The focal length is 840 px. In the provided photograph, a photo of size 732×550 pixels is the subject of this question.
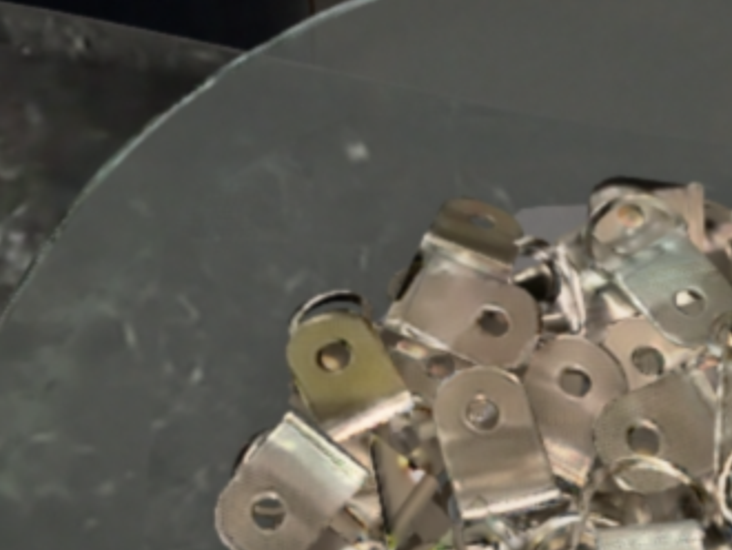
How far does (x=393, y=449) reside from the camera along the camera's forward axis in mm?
121

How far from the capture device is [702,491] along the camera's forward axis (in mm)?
115

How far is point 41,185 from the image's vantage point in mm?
152

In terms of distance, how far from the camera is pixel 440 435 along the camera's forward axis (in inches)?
4.70

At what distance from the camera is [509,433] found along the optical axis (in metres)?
0.120

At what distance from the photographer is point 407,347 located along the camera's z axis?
5.07 inches

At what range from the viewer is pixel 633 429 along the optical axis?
0.121m

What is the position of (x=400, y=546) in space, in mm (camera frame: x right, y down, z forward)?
(5, 39, 120)

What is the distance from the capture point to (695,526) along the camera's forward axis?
0.372 feet

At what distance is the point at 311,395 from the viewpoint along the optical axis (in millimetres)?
122
